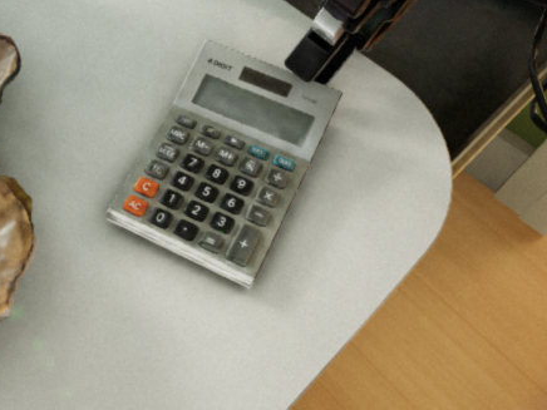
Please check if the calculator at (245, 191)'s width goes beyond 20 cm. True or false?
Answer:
False.
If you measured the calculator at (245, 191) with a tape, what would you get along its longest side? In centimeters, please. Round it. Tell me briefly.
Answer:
Approximately 14 cm.
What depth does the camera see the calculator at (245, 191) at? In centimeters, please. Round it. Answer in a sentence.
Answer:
Its depth is about 35 cm.
